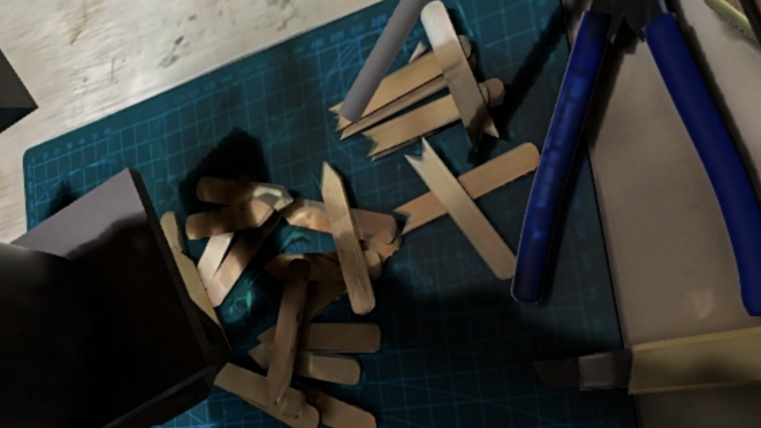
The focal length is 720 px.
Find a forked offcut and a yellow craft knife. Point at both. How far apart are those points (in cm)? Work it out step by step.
Forked offcut: pixel (451, 194), depth ≈ 25.8 cm
Yellow craft knife: pixel (687, 366), depth ≈ 21.3 cm
Difference across the image ≈ 8.6 cm
Depth difference = 25.8 - 21.3 = 4.5 cm
Distance = sqrt(difference across the image^2 + depth difference^2) = sqrt(8.6^2 + 4.5^2) = 9.7 cm
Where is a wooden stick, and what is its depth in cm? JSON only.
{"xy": [291, 408], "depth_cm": 28.2}
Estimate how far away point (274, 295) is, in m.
0.30
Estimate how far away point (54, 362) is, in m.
0.18
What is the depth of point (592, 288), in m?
0.23
